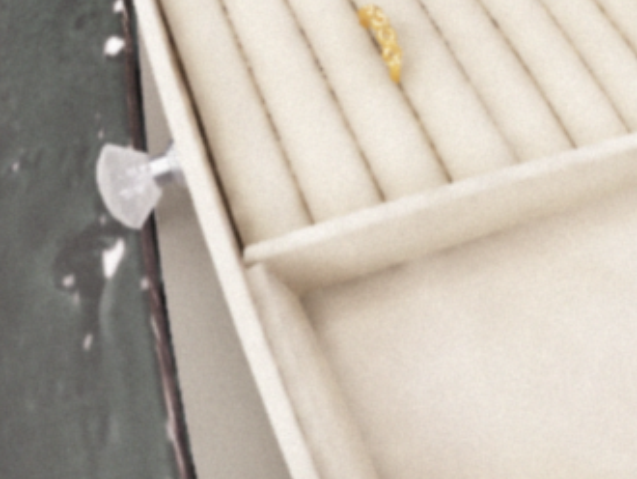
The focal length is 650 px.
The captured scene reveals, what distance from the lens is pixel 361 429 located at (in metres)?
0.121

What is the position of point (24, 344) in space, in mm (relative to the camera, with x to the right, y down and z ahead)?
(-68, 22, 136)

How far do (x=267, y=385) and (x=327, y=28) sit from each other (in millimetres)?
90

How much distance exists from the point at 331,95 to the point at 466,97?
30 millimetres

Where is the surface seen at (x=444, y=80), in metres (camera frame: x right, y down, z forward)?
(0.027, -0.036, 0.140)

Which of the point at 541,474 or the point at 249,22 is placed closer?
the point at 541,474

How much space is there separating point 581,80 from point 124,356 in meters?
0.120

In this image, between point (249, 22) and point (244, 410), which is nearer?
point (244, 410)

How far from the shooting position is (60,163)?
0.157 metres

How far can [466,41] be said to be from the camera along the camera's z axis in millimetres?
147

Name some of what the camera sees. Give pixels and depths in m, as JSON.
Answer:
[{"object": "beige jewelry tray", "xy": [425, 257], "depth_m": 0.136}]

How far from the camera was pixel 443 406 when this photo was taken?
12.2 centimetres

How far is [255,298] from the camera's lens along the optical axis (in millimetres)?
115

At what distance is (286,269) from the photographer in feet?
0.406

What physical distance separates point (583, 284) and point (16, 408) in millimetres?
128

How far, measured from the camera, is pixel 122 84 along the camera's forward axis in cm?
16.6

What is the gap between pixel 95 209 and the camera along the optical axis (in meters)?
0.149
